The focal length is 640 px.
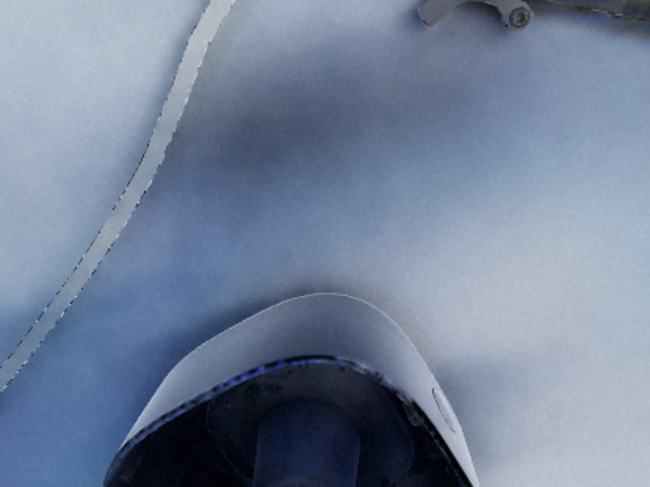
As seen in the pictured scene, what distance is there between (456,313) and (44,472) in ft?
0.444

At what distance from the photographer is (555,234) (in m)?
0.167

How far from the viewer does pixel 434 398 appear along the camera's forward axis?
15.4cm

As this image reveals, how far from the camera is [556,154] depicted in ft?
0.528

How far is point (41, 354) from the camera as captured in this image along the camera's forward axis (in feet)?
0.608

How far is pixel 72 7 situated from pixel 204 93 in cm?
3.7

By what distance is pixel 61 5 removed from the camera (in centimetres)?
15.7

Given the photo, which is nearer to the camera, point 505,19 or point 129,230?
point 505,19

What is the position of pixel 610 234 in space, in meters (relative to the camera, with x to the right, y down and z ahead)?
(0.073, -0.002, 0.166)

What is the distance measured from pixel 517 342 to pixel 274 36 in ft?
0.337

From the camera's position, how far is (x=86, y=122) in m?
0.165

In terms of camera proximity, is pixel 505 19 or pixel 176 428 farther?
pixel 176 428

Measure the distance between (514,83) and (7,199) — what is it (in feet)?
0.442

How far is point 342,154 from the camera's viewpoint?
0.164 m

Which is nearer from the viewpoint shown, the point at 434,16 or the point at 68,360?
the point at 434,16

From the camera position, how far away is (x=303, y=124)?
0.162 m

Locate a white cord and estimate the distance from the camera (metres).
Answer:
[166, 116], 0.158 metres

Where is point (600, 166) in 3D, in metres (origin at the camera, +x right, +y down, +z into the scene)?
(0.069, -0.019, 0.161)
